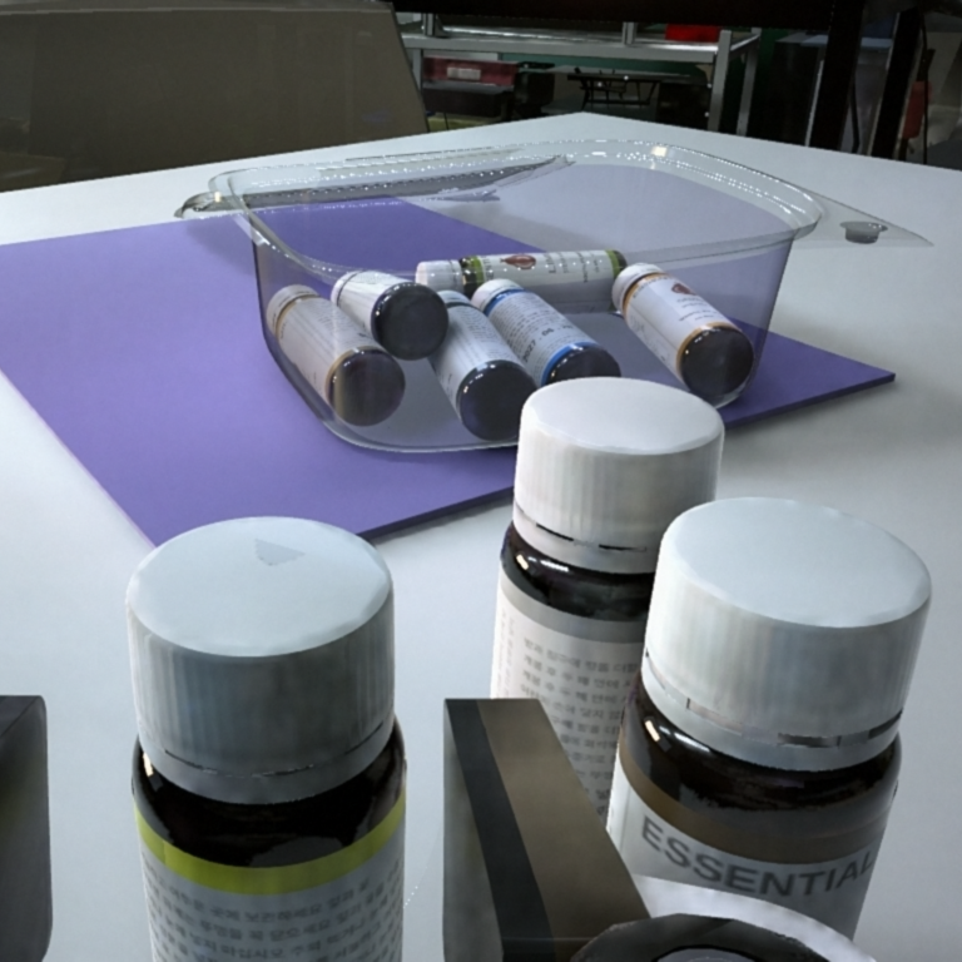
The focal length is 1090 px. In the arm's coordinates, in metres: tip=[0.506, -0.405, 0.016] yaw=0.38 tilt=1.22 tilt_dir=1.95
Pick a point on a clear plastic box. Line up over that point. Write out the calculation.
Clear plastic box: pixel (405, 391)
Going straight down, the gripper lands: below the picture
Offset right in the picture ≈ 0.021 m
Offset up in the picture ≈ 0.208 m
Picture right, in the arm's axes = (cos(yaw), sin(yaw)) = (cos(0.38), sin(0.38)) = (0.929, 0.371)
Picture up, in the arm's axes = (-sin(yaw), cos(yaw)) = (-0.371, 0.929)
Move = offset right · picture right + offset up · picture up = 0.021 · (0.929, 0.371) + 0.208 · (-0.371, 0.929) = (-0.058, 0.201) m
New position = tip + move = (0.506, -0.405) + (-0.058, 0.201) = (0.448, -0.204) m
Length of the move = √((-0.058)² + 0.201²) = 0.209 m
Lined up to begin with (within 0.02 m)? 0.209 ≥ 0.02, so no
